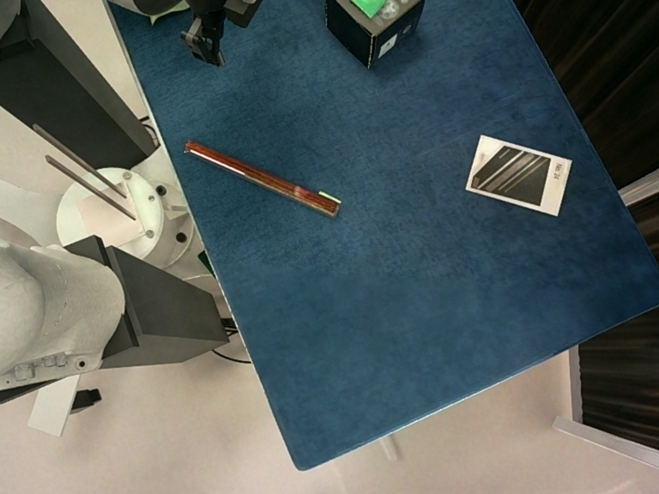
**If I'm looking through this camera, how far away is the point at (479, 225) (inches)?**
about 32.1 inches

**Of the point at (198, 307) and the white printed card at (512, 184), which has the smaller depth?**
the white printed card at (512, 184)

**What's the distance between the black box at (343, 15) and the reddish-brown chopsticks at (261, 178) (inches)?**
about 10.4 inches

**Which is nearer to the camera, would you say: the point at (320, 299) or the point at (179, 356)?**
the point at (320, 299)

